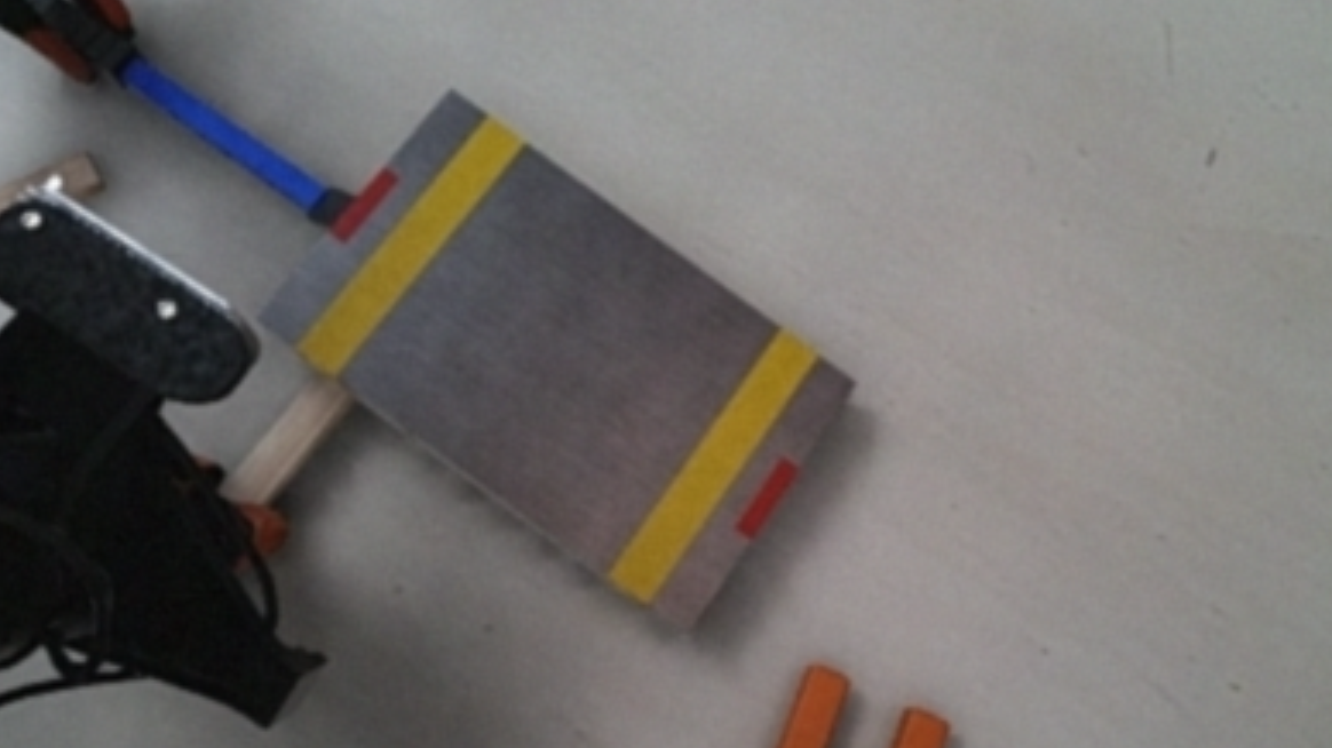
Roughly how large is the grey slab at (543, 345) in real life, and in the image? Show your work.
True span ≈ 20.0 cm
Endpoints: (350, 204), (771, 511)
Span in the image = sqrt((771 - 350)^2 + (511 - 204)^2) = 521 px
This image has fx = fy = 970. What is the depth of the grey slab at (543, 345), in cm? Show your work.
Depth = focal length * true span / span in the image = 970 * 20.0 / 521 = 37.2 cm
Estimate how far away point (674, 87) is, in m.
0.443
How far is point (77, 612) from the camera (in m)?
0.259
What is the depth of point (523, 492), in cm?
36.2
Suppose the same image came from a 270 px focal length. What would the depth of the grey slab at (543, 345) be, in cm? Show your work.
Depth = focal length * true span / span in the image = 270 * 20.0 / 521 = 10.4 cm
